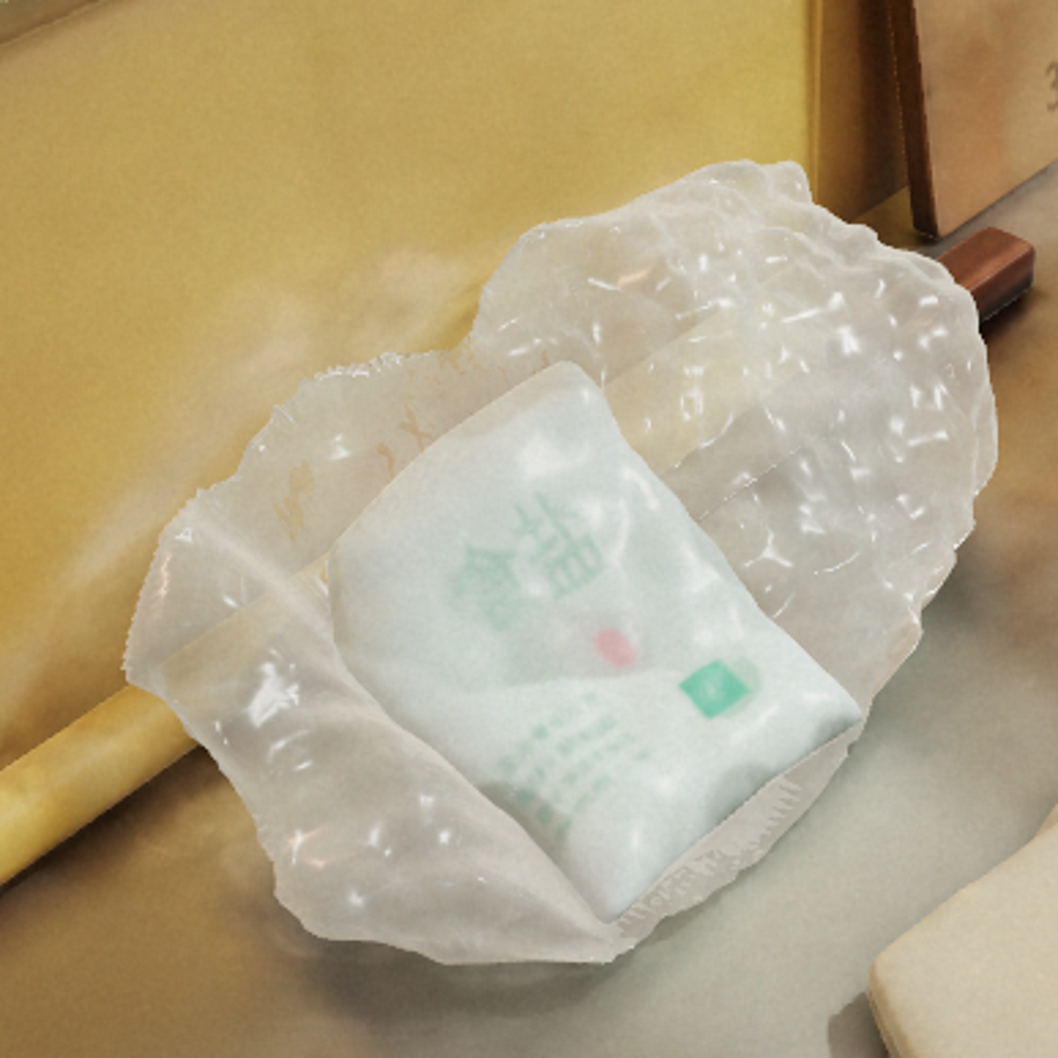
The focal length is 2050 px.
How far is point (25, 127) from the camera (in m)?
0.615
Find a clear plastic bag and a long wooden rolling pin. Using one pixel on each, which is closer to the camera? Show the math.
Clear plastic bag: pixel (865, 378), depth ~ 74.9 cm
Long wooden rolling pin: pixel (75, 796), depth ~ 67.8 cm
Depths: 67.8 < 74.9
Closer: long wooden rolling pin
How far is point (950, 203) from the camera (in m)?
0.935
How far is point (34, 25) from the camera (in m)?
0.603
